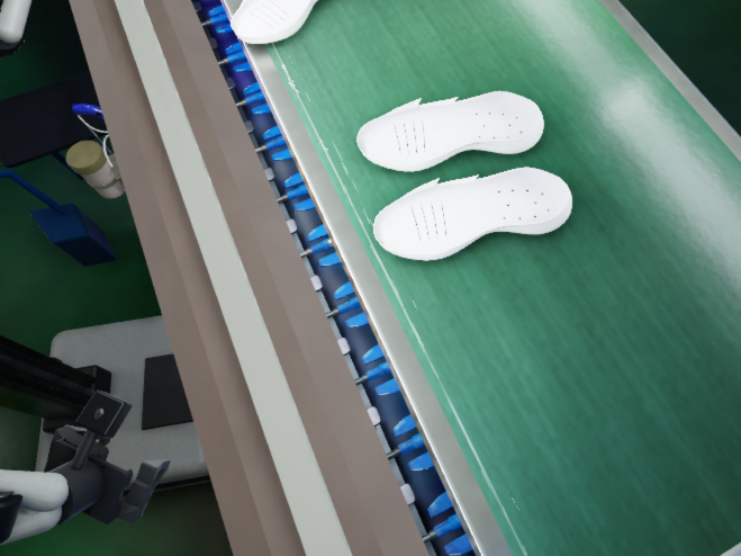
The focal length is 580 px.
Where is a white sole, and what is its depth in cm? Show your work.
Location: (434, 227)
Edges: (374, 234), (568, 187)
Apparent size = sqrt((568 - 374)^2 + (234 - 187)^2) = 200 px
Actual size ≈ 24.8 cm
Distance = focal length * actual size / apparent size = 580 * 24.8 / 200 = 71.9 cm
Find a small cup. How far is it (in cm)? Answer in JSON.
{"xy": [90, 163], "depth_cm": 124.8}
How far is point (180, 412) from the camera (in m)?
1.586
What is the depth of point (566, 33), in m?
0.883
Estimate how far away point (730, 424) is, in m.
0.624
